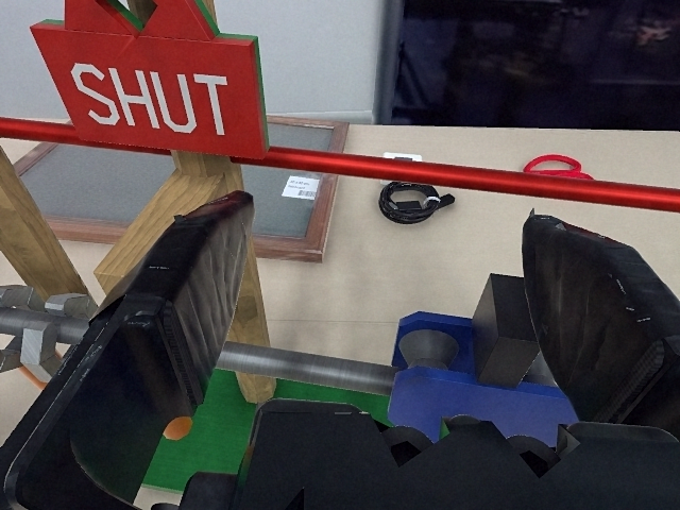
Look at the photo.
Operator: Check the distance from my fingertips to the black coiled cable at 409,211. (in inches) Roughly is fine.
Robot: 14 inches.
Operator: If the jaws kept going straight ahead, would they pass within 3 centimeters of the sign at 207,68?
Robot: No.
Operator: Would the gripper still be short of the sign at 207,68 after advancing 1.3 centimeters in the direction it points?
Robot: Yes.
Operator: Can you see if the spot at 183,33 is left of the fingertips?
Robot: Yes.
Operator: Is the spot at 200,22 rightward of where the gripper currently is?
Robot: No.
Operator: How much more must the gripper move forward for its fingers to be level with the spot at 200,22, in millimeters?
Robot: 30 millimeters.
